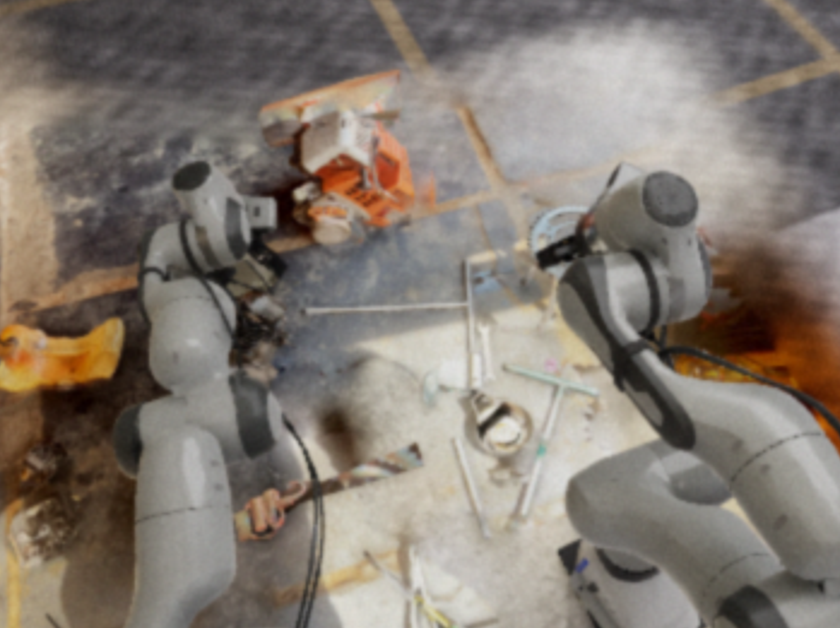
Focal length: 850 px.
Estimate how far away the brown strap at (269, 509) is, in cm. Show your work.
True size ≈ 13.2 cm
Endpoints: (239, 538), (300, 481)
Apparent size = √((300 − 239)² + (538 − 481)²) = 83 px
Distance from the camera = focal length × true size ÷ apparent size = 850 × 13.2 ÷ 83 = 135.2 cm
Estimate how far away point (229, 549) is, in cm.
101.0
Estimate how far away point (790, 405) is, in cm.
84.2
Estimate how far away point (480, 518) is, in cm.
142.4
